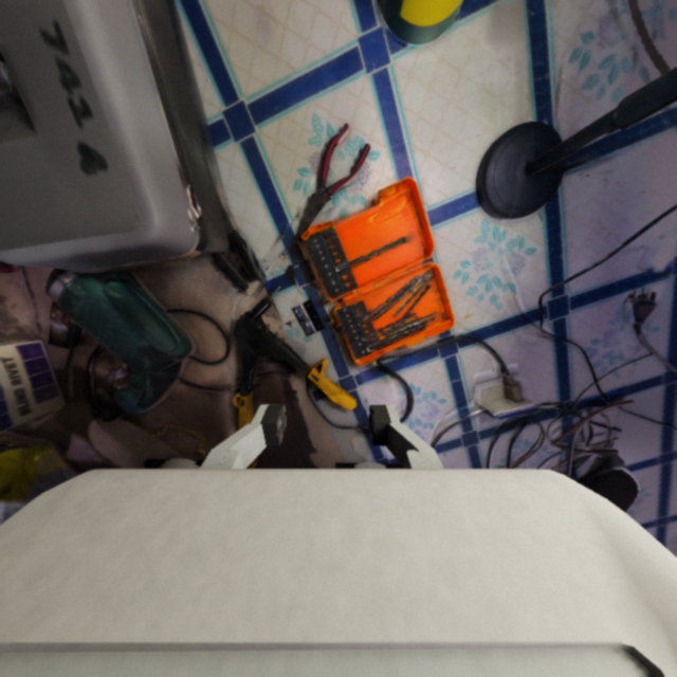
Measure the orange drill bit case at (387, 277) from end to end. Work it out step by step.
Actual size ~ 25.6 cm
Opposite edges: (360, 213), (415, 343)
Size in pixels = sqrt((415 - 360)**2 + (343 - 213)**2) = 141 px
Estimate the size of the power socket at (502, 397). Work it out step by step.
Actual size ~ 10.5 cm
Opposite edges: (479, 403), (530, 390)
Size in pixels = sqrt((530 - 479)**2 + (403 - 390)**2) = 53 px
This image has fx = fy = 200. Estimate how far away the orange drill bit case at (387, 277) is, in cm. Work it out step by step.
Depth = focal length * actual size / size in pixels = 200 * 25.6 / 141 = 36.3 cm
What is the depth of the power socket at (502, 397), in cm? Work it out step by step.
Depth = focal length * actual size / size in pixels = 200 * 10.5 / 53 = 39.6 cm
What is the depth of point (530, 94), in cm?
30.1
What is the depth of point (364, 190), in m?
0.333
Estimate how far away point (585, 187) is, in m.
0.335
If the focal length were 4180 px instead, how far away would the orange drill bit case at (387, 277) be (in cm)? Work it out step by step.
Depth = focal length * actual size / size in pixels = 4180 * 25.6 / 141 = 758.9 cm
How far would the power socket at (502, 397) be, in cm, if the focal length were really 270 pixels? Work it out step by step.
Depth = focal length * actual size / size in pixels = 270 * 10.5 / 53 = 53.5 cm
